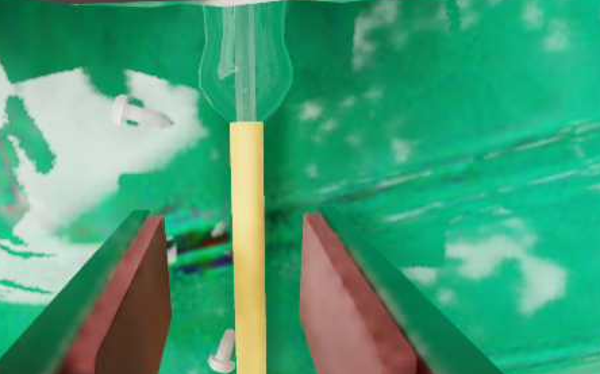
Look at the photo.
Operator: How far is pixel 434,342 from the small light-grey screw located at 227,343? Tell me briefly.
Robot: My estimate is 0.061 meters.
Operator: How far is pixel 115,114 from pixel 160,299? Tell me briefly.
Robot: My estimate is 0.039 meters.
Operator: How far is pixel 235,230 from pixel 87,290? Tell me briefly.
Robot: My estimate is 0.037 meters.
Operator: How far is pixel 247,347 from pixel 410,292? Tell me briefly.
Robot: My estimate is 0.045 meters.
